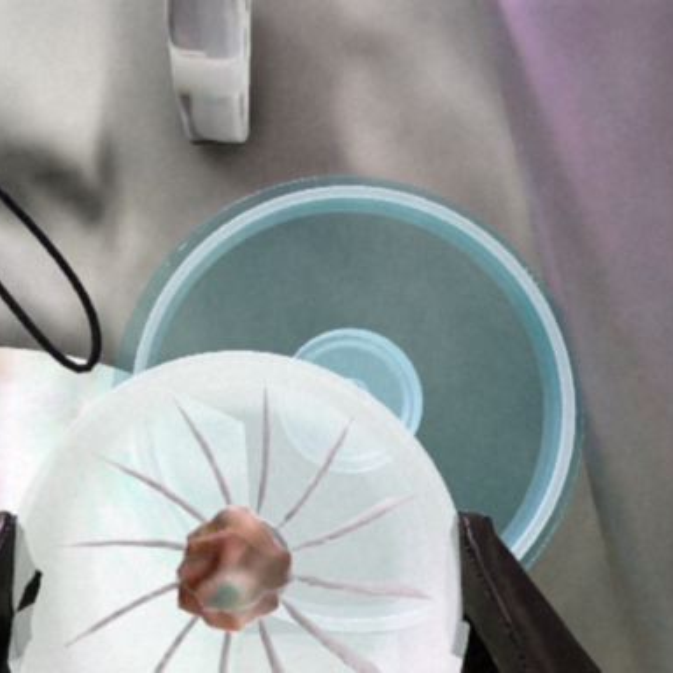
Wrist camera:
[request] find the forward offset of the white slab from the fingertips along the tool axis
[A] 0.077 metres
[B] 0.685 metres
[C] 0.331 metres
[D] 0.160 metres
[reply] A
